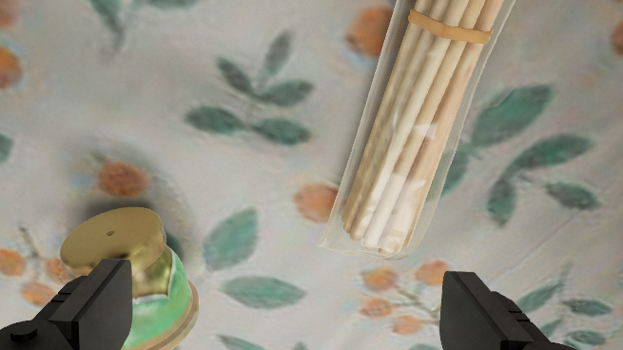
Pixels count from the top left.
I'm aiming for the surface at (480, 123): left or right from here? right
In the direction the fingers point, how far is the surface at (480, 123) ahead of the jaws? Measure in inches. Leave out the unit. 3.5
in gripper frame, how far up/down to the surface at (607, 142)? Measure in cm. 2.8 up
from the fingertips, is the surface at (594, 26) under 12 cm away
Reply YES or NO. NO
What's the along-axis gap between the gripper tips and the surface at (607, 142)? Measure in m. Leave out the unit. 0.092
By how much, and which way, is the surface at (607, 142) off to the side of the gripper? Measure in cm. 14.2 to the right
